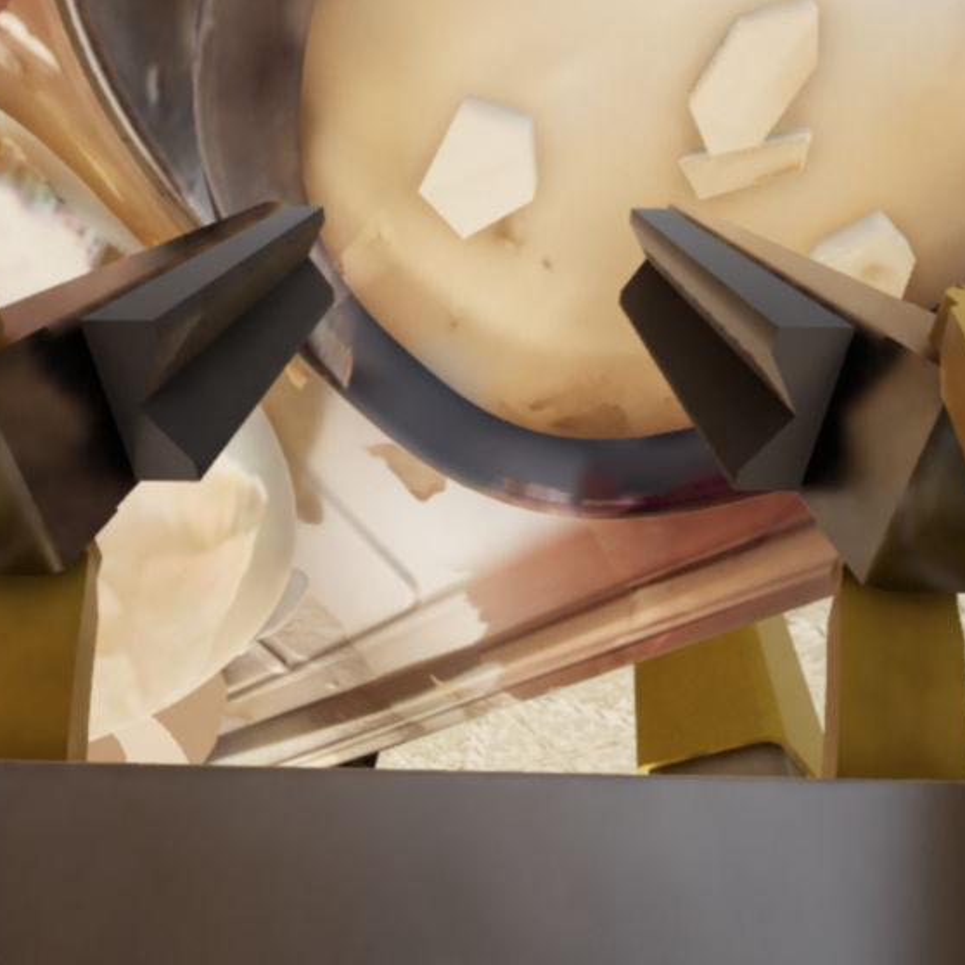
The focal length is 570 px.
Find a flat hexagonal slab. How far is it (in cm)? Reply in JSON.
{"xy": [754, 45], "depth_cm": 16.0}
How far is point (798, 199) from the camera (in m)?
0.19
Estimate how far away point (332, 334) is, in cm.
21.8
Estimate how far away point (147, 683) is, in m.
0.18
